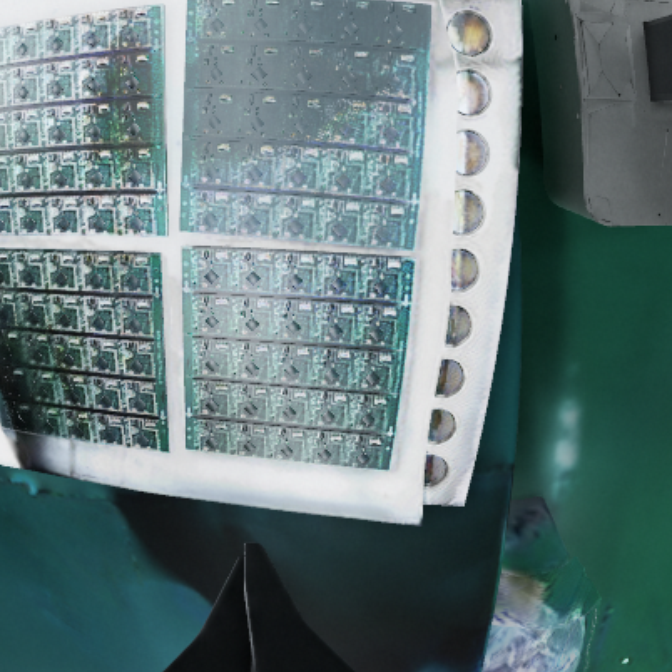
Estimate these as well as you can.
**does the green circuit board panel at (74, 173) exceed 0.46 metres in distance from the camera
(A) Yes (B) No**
(B) No

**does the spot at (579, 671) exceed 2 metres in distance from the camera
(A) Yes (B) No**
(B) No

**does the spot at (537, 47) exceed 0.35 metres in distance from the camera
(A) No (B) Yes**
(B) Yes

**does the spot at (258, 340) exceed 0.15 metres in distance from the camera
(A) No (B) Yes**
(B) Yes

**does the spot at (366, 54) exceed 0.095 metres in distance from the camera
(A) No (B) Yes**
(B) Yes

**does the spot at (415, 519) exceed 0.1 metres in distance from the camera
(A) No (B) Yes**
(B) Yes

